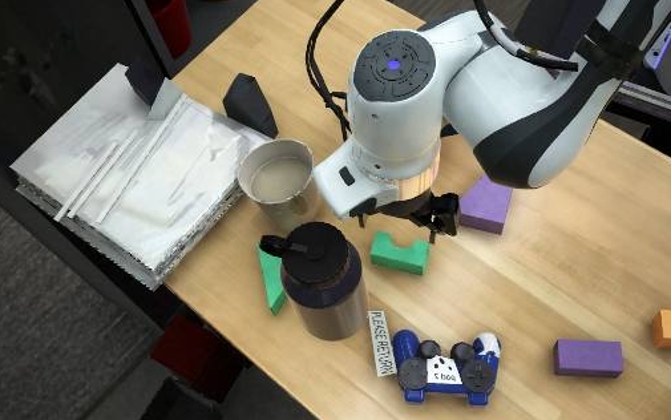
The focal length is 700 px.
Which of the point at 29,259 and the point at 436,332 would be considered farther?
the point at 29,259

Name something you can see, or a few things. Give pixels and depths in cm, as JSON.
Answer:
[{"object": "purple block", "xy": [579, 362], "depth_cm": 85.4}, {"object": "green arch block", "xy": [384, 246], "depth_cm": 95.3}, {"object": "beige cup", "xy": [288, 200], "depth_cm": 91.6}]

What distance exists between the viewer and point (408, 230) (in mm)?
999

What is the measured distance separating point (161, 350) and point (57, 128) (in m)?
0.837

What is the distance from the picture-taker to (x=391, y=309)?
94.9 centimetres

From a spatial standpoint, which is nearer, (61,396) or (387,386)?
(387,386)

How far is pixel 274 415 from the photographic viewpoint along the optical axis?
1907 mm

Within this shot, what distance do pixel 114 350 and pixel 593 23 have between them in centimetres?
179.7

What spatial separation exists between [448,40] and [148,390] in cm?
164.2

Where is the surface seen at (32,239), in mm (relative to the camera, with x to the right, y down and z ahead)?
(-969, 96, 2252)

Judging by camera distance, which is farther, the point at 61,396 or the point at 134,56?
the point at 61,396

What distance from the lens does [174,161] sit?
1.018 meters

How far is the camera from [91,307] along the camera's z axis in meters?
2.116

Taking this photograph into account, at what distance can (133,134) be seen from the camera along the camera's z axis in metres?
1.045

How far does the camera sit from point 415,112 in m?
0.592

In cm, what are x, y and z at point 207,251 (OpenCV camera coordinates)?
(-18.5, 6.1, 101.9)

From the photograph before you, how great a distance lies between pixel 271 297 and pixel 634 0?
0.581 meters

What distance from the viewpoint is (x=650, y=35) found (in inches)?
22.01
